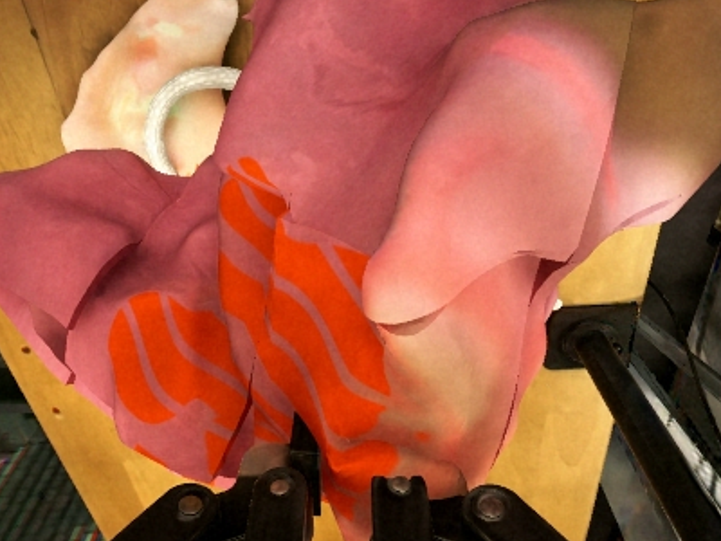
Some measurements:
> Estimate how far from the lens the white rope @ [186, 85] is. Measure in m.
0.349
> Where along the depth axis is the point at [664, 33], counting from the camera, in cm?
13.5
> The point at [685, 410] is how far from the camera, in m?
1.437
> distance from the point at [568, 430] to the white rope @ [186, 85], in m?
0.489
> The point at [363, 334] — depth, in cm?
11.8
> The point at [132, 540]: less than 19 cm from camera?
yes
